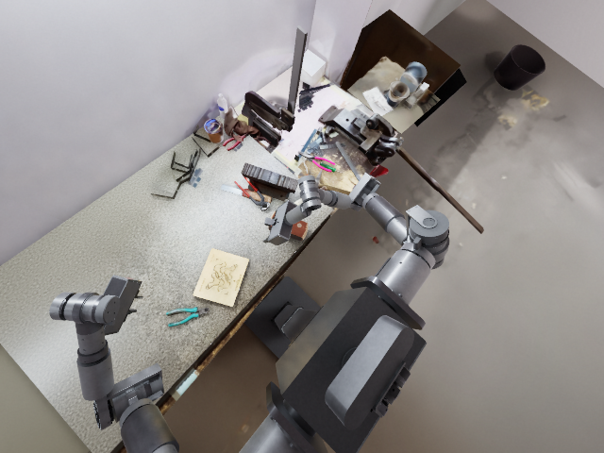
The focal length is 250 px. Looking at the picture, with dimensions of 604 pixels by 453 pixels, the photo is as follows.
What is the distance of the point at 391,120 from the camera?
5.231ft

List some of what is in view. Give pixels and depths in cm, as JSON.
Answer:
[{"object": "light wooden template board", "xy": [221, 282], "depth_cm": 104.0}, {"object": "long thin lever", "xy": [412, 160], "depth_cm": 127.5}, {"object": "dark corrugated block", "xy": [284, 184], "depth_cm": 111.3}, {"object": "black metal bench machine", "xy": [252, 97], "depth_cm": 120.0}]

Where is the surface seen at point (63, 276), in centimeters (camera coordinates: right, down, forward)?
(-94.2, 19.6, 97.9)

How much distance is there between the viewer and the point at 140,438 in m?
0.53

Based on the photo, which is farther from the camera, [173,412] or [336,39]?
[173,412]

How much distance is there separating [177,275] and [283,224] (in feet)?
1.75

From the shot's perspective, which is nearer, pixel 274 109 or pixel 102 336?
pixel 102 336

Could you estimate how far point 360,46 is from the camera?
5.752 feet

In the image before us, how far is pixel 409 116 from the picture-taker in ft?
5.34

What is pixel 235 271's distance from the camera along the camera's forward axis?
3.482ft

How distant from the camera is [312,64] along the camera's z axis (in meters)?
1.39

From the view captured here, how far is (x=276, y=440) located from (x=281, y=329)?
30.15 inches

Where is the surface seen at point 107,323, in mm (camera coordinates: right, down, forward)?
(-409, 203, 520)

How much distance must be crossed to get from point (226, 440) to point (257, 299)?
4.267 ft

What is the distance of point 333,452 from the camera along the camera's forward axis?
5.708 ft

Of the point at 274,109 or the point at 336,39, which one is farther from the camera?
the point at 336,39

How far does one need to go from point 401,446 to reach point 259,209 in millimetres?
2036

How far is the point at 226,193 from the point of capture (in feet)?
3.86
